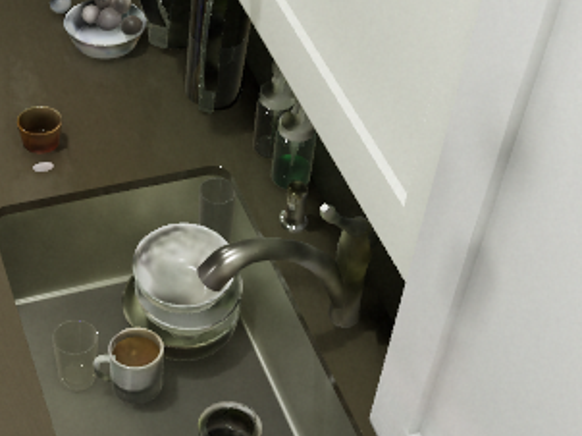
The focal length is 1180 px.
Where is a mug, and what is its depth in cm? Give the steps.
Location: (141, 381)
Opposite edges: (129, 328), (129, 402)
Apparent size = 402 − 328 = 74 px
True size ≈ 11.6 cm
Distance from the camera = focal length × true size / apparent size = 1180 × 11.6 / 74 = 185.0 cm
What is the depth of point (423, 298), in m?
0.866
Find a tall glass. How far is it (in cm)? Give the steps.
Location: (212, 209)
Opposite edges: (198, 210), (235, 210)
Apparent size = 235 − 198 = 37 px
True size ≈ 5.8 cm
Distance from the camera = focal length × true size / apparent size = 1180 × 5.8 / 37 = 185.0 cm
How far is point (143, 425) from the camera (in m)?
1.814
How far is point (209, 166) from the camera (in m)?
1.875
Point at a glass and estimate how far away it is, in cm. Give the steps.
Location: (74, 336)
Opposite edges: (75, 320), (75, 391)
Apparent size = 391 − 320 = 71 px
True size ≈ 11.2 cm
Distance from the camera = focal length × true size / apparent size = 1180 × 11.2 / 71 = 186.1 cm
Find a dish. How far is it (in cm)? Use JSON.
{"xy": [97, 37], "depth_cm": 206.7}
